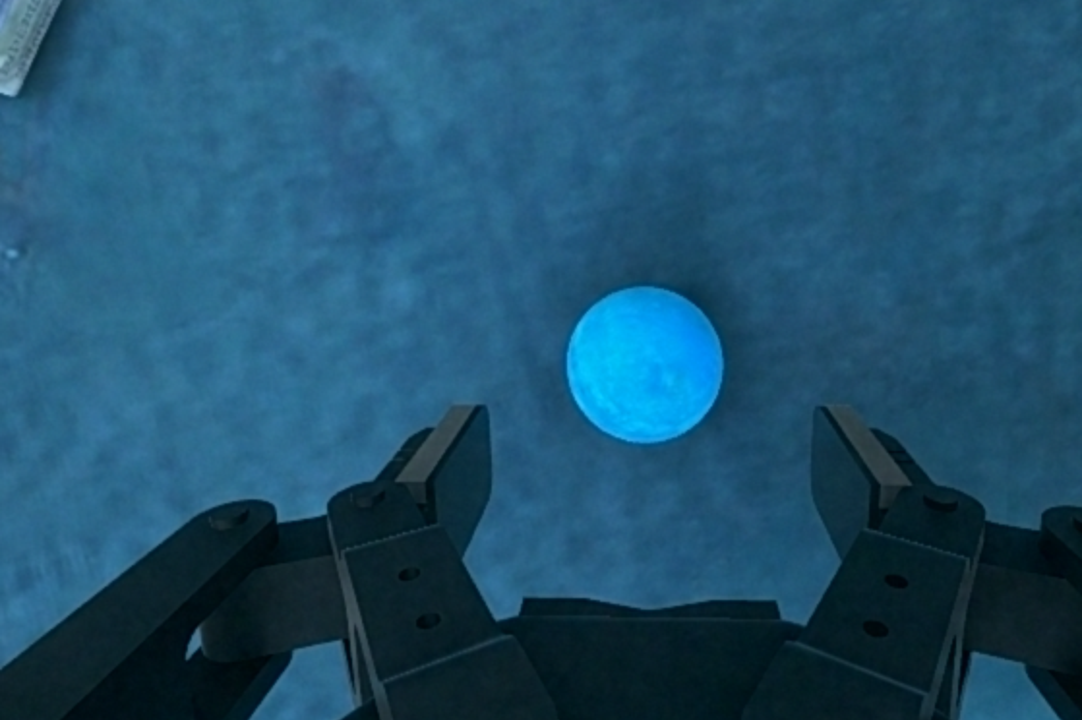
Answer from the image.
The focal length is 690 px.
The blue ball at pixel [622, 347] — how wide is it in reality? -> 4.8 centimetres
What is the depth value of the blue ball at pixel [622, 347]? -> 20.1 centimetres
